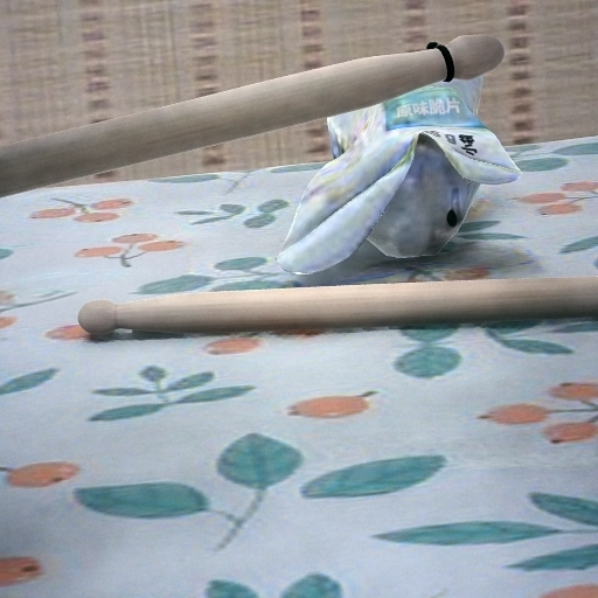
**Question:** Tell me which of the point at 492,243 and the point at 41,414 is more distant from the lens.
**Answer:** The point at 492,243

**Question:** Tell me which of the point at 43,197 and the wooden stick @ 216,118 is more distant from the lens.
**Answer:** The point at 43,197

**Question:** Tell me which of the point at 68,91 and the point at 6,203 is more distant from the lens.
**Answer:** The point at 68,91

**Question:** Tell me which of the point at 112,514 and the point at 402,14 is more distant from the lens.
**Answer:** The point at 402,14

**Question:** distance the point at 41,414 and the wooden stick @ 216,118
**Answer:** 138 mm

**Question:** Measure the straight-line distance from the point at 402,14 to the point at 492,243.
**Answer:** 392 mm

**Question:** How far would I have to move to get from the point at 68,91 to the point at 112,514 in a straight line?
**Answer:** 651 mm

